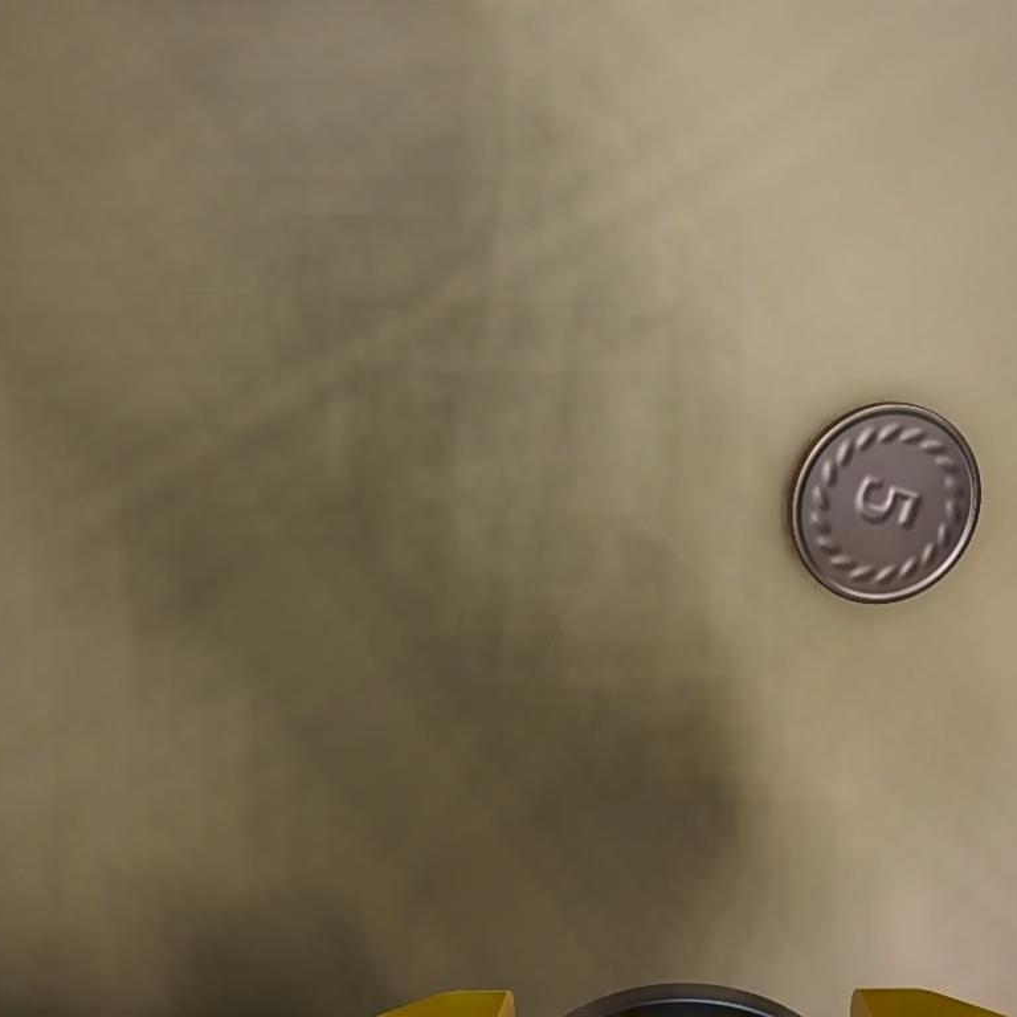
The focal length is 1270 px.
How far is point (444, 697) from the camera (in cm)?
14.4
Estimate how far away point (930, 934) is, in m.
0.168
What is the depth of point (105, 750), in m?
0.136
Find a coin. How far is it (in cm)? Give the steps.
Location: (845, 514)
Edges: (811, 575), (957, 429)
Span in pixels = √((957 − 811)² + (575 − 429)²) = 206 px
Real span ≈ 2.4 cm
Depth = focal length × real span ÷ span in pixels = 1270 × 2.4 ÷ 206 = 14.8 cm
